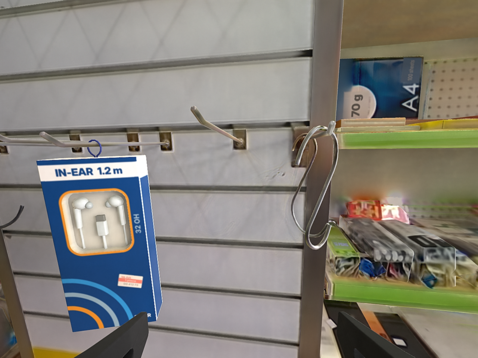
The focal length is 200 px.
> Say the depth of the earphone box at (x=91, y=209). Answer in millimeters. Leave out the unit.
197
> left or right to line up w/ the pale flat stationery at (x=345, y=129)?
right
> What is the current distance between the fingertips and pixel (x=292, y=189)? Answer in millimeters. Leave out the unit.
247
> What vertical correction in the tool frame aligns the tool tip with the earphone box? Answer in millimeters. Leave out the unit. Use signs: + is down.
-29
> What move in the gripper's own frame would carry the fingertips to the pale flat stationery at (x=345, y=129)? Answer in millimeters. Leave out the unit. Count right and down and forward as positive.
179, -118, 255
